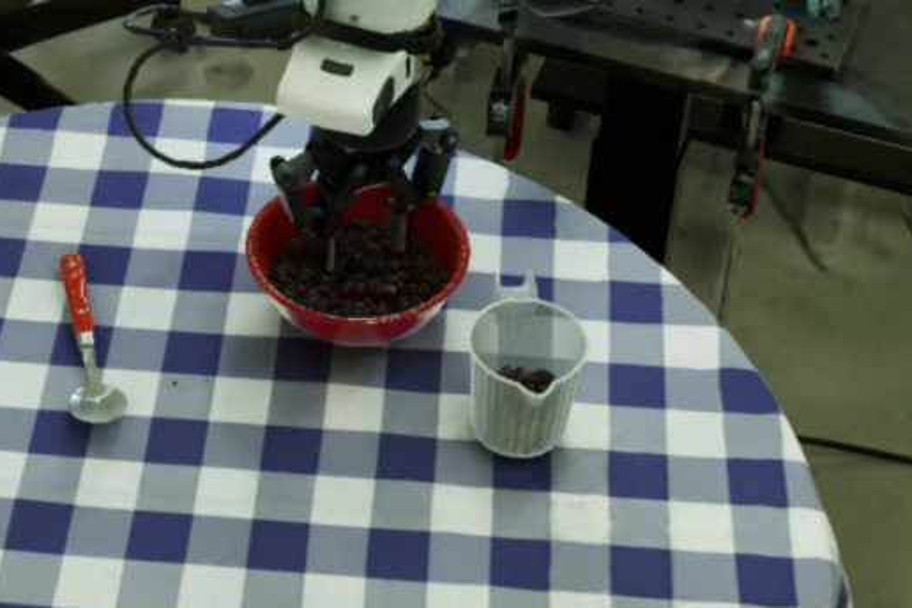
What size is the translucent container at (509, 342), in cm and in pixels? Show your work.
Real size ≈ 11.0 cm
Edge pixels: (495, 452), (541, 300)
Size in pixels = √((541 - 495)² + (452 - 300)²) = 159 px
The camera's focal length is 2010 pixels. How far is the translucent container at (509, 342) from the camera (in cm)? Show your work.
Depth = focal length · real size / size in pixels = 2010 · 11.0 / 159 = 139.1 cm
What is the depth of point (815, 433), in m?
2.451
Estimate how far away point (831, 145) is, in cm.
267.5
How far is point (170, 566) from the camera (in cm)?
133.9
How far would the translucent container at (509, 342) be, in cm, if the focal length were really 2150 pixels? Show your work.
Depth = focal length · real size / size in pixels = 2150 · 11.0 / 159 = 148.7 cm
